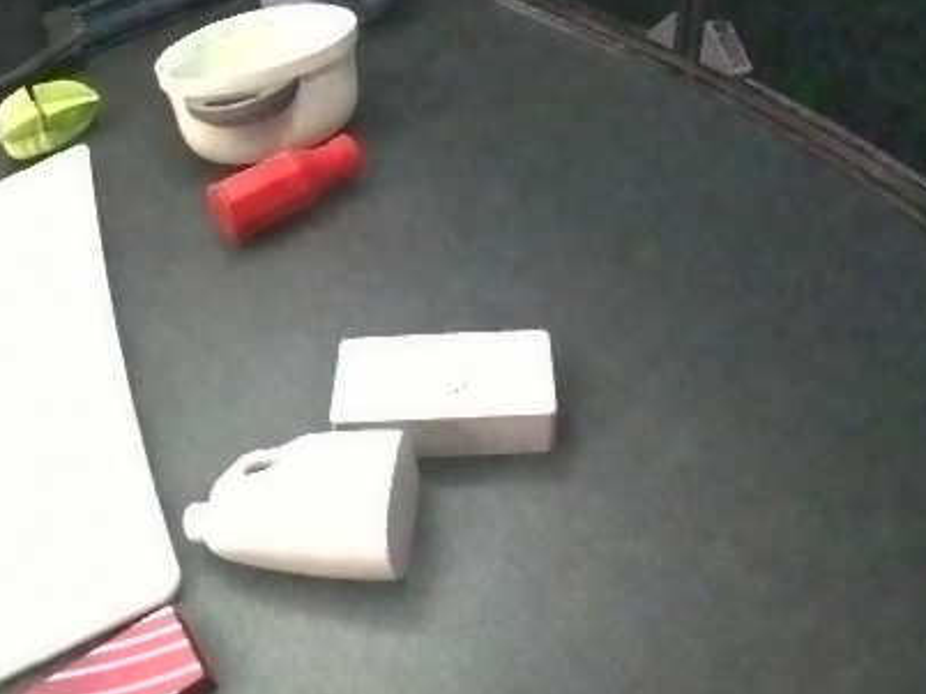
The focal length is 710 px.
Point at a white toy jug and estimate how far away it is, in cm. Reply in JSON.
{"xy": [369, 487], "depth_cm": 18.5}
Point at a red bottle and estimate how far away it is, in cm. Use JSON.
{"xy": [307, 171], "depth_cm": 29.8}
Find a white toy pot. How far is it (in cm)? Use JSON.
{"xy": [293, 91], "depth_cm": 31.1}
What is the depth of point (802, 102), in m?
0.368
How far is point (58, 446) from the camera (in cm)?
22.4
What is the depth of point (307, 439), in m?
0.201
